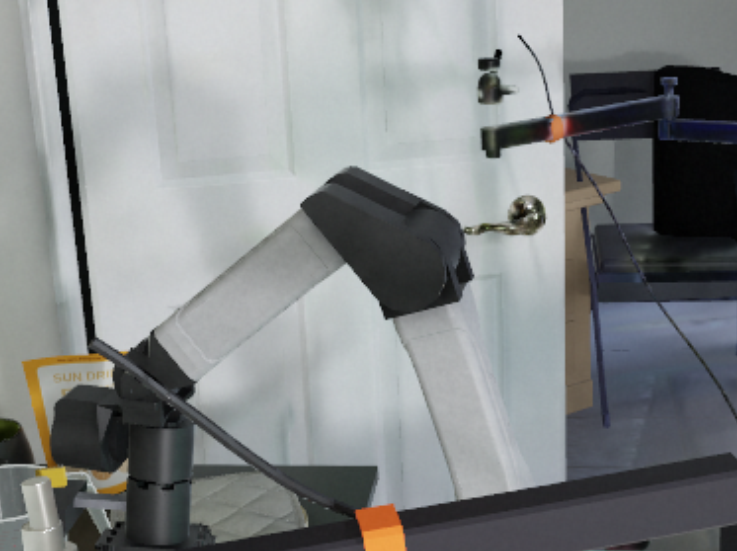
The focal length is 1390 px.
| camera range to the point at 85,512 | 1.61 m |
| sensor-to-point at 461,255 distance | 1.11 m |
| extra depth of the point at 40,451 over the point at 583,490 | 1.41 m |
